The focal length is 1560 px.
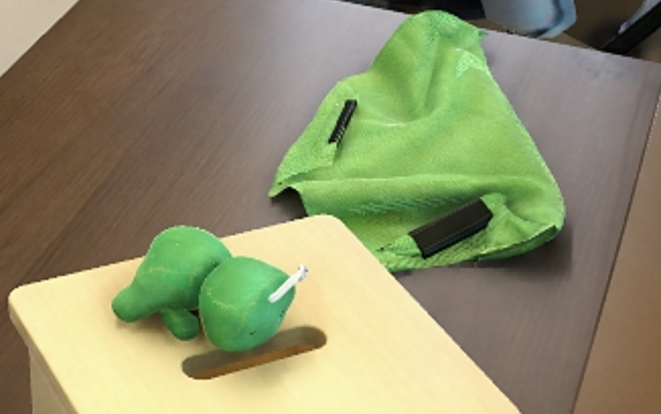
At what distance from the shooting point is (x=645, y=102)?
100.3 cm

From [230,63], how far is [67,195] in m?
0.18

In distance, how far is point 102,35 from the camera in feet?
3.37

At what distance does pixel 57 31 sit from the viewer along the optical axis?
1028mm

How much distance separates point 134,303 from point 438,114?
0.38 metres

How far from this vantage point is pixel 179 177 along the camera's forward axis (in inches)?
35.03

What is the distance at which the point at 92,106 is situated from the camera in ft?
3.12

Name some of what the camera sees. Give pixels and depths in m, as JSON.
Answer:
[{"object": "green plush toy", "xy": [254, 303], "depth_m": 0.564}, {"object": "green towel", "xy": [402, 191], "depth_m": 0.857}]

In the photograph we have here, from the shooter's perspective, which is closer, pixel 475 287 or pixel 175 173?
pixel 475 287

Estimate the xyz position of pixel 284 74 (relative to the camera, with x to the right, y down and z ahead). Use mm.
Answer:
(-29, -85, 1001)

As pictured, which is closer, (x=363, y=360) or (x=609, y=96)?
(x=363, y=360)

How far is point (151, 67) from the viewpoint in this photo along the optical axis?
3.265 ft

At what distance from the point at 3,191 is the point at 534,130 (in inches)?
12.77

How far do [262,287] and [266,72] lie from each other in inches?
17.60

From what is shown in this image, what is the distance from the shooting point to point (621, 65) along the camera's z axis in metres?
1.04

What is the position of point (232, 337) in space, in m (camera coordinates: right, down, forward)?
(-0.036, 0.048, 0.567)

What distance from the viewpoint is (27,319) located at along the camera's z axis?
59.3 centimetres
